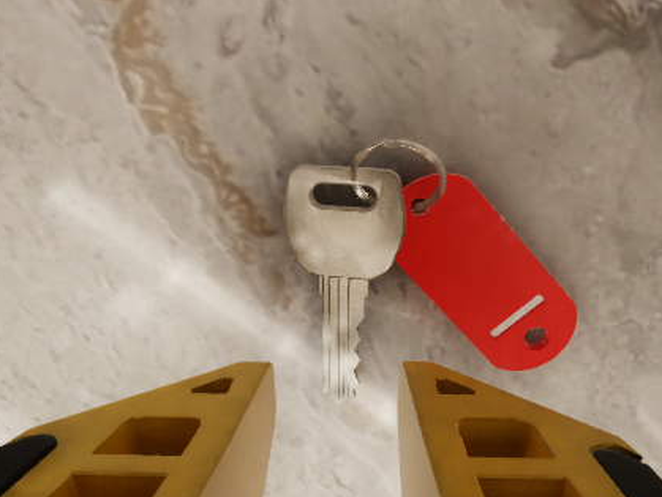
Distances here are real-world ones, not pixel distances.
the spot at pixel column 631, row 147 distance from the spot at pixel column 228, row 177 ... 8.1 centimeters.
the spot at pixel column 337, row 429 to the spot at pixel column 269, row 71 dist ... 8.0 centimeters.
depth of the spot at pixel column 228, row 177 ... 11.2 centimeters.
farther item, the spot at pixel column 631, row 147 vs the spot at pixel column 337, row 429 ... The spot at pixel column 337, row 429.
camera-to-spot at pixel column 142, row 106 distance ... 10.9 centimeters.
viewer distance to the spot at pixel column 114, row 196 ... 11.5 centimeters.
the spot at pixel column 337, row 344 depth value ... 11.9 centimeters.
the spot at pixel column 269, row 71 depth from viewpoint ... 10.5 centimeters.
